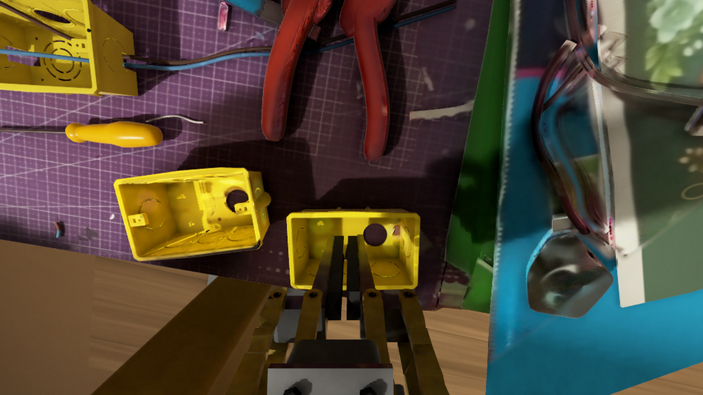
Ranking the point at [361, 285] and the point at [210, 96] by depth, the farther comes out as the point at [210, 96].
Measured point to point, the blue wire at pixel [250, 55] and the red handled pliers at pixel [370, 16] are 104 mm apart.
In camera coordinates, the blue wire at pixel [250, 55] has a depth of 221 mm.
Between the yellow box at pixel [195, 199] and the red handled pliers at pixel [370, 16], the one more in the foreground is the red handled pliers.
